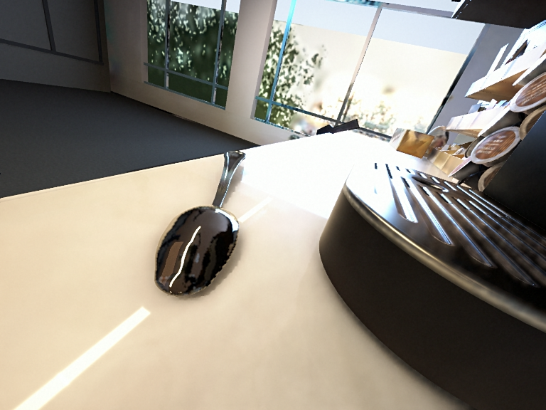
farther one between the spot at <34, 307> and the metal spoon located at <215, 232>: The metal spoon located at <215, 232>.
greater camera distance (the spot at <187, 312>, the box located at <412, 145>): The box located at <412, 145>.
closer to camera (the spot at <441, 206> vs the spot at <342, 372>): The spot at <342, 372>.
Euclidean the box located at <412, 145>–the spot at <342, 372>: 105 centimetres.
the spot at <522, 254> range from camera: 8 centimetres.
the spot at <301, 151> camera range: 37 centimetres.
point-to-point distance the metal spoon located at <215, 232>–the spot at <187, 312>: 3 centimetres.
